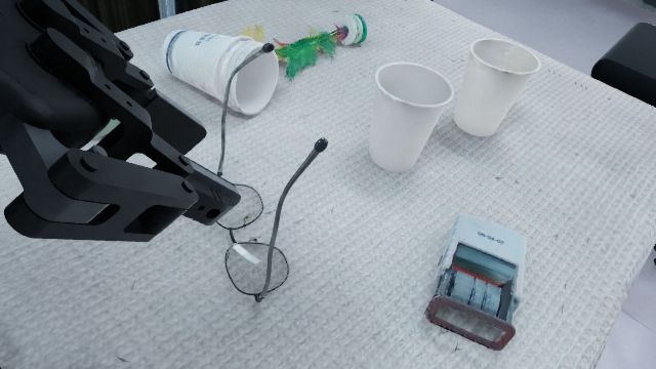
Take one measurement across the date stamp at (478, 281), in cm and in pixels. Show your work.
Actual span: about 6.3 cm
Edges: (437, 270), (521, 294)
Span in pixels = sqrt((521 - 437)^2 + (294 - 270)^2) = 87 px
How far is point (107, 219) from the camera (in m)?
0.146
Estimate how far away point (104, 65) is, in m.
0.194
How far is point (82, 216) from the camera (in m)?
0.136
